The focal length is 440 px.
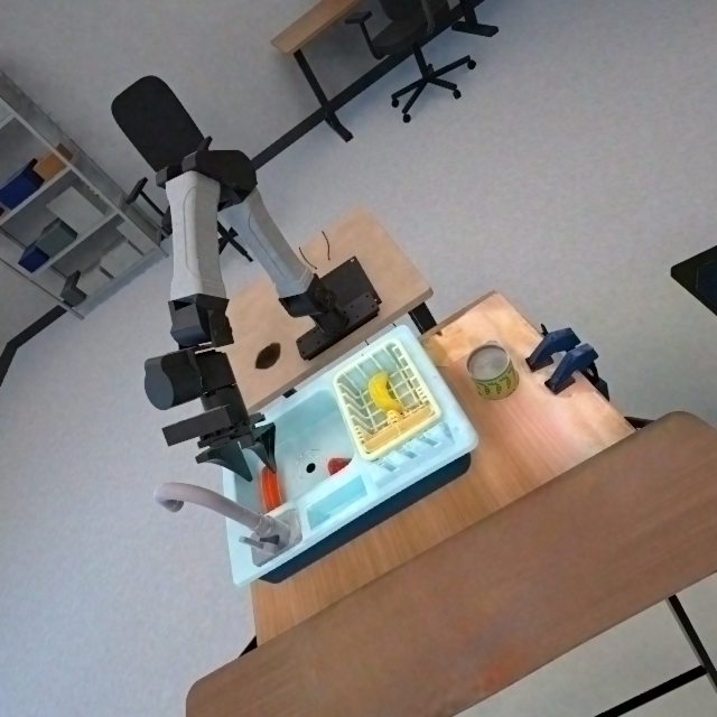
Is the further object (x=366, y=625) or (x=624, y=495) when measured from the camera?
(x=366, y=625)

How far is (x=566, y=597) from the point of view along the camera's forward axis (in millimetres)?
404

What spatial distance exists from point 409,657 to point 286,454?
1.315ft

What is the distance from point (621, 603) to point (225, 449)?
1.698 ft

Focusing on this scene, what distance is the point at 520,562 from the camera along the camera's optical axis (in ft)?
1.437

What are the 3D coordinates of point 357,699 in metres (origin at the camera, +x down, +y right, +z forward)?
(0.338, -0.001, 0.438)

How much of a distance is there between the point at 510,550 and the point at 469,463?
16.6 cm

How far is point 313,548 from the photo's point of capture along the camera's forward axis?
2.000 ft

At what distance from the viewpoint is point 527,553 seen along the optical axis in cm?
44.0

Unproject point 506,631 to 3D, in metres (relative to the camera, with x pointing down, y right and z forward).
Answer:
(0.254, 0.138, 0.411)

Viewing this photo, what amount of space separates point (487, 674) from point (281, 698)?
22.7 centimetres

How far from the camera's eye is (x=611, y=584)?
39.4 cm

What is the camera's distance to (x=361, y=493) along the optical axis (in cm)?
62.9

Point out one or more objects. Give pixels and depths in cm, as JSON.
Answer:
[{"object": "yellow dish rack", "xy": [385, 443], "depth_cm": 60.6}, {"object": "yellow banana", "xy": [381, 390], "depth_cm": 70.2}, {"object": "gray faucet spout", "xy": [220, 504], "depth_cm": 50.5}]

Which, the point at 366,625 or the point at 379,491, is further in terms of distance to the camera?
the point at 379,491

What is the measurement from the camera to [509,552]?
44.8 cm

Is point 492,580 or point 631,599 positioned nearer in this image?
point 631,599

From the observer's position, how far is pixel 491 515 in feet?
1.566
